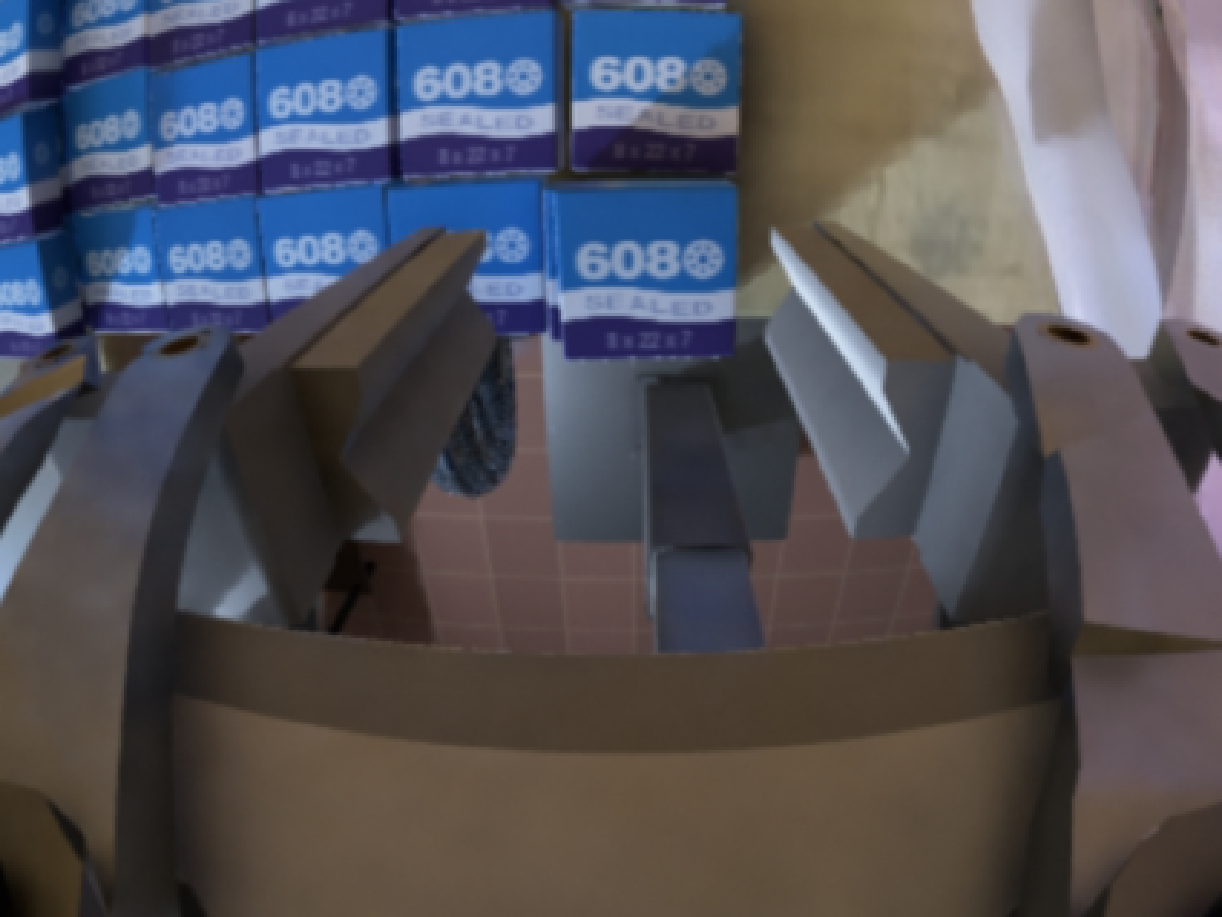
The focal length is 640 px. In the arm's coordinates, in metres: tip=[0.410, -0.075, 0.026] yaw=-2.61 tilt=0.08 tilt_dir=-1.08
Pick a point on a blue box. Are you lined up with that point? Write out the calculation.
Blue box: at (645, 294)
Going straight down, the gripper lands at: (630, 264)
Offset right in the picture ≈ 0.004 m
Offset up in the picture ≈ -0.006 m
Picture right, in the arm's axes = (cos(yaw), sin(yaw)) = (cos(-2.61), sin(-2.61)) = (-0.862, -0.507)
Picture up, in the arm's axes = (-sin(yaw), cos(yaw)) = (0.507, -0.862)
Move = offset right · picture right + offset up · picture up = 0.004 · (-0.862, -0.507) + (-0.006) · (0.507, -0.862) = (-0.006, 0.003) m
New position = tip + move = (0.410, -0.075) + (-0.006, 0.003) = (0.404, -0.072) m
Length of the move = √((-0.006)² + 0.003²) = 0.007 m
Lined up (within 0.02 m)? 0.007 < 0.02, so yes
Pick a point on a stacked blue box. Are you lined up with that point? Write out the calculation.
Stacked blue box: at (674, 104)
Going straight down, the gripper lands at: (630, 264)
Offset right in the picture ≈ 0.010 m
Offset up in the picture ≈ 0.033 m
Picture right, in the arm's axes = (cos(yaw), sin(yaw)) = (cos(-2.61), sin(-2.61)) = (-0.862, -0.507)
Picture up, in the arm's axes = (-sin(yaw), cos(yaw)) = (0.507, -0.862)
Move = offset right · picture right + offset up · picture up = 0.010 · (-0.862, -0.507) + 0.033 · (0.507, -0.862) = (0.008, -0.034) m
New position = tip + move = (0.410, -0.075) + (0.008, -0.034) = (0.418, -0.109) m
Length of the move = √(0.008² + (-0.034)²) = 0.035 m
Lined up (within 0.02 m)? 0.035 ≥ 0.02, so no
